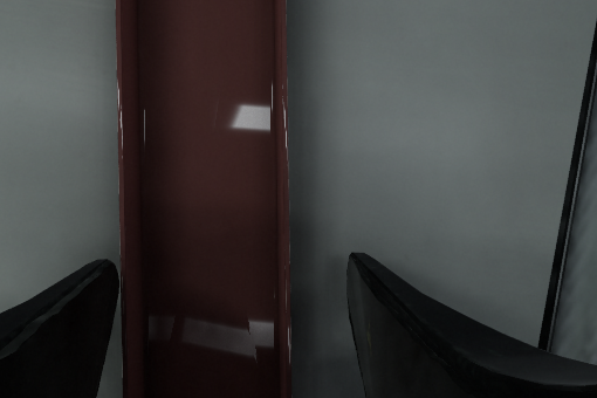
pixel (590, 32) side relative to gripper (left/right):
right
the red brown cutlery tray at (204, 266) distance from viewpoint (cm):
16.3
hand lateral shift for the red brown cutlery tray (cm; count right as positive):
-0.8
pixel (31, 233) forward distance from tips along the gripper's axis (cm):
1.7
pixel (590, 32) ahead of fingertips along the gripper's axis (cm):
6.4
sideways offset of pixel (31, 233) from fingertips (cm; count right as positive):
-6.3
